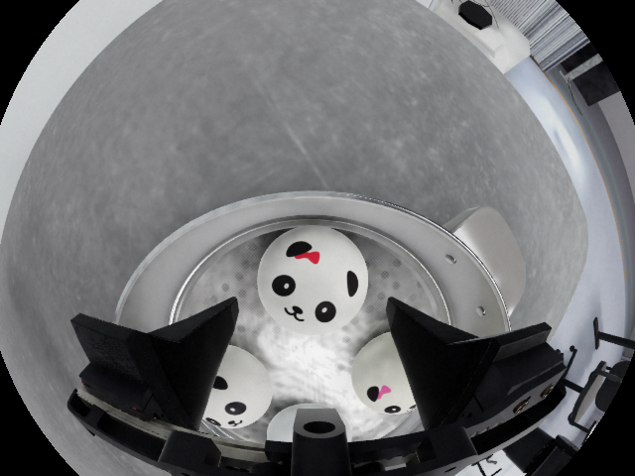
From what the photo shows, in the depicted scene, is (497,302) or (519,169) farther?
(519,169)

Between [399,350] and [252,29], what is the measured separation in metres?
0.310

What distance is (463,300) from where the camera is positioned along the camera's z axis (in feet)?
0.432

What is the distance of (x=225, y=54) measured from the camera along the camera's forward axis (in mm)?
170

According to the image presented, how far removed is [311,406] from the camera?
14.7 cm

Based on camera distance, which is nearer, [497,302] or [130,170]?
[497,302]

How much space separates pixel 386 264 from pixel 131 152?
0.828ft

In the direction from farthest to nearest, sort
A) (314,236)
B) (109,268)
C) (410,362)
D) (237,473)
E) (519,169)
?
(519,169)
(109,268)
(314,236)
(410,362)
(237,473)

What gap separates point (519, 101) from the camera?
0.186 m

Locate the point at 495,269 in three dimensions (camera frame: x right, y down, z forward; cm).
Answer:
(10.0, 1.8, 10.3)

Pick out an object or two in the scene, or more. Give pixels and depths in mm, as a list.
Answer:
- white panda bun (324, 276): 115 mm

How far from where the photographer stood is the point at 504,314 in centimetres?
9.0

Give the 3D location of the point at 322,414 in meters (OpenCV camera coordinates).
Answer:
(0.001, 0.042, 0.044)

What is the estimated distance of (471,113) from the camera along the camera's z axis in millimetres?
179

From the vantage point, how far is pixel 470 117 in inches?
7.05

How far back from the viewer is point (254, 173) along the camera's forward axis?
168mm

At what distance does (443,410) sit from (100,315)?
0.290 metres

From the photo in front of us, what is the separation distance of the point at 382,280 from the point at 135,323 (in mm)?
170
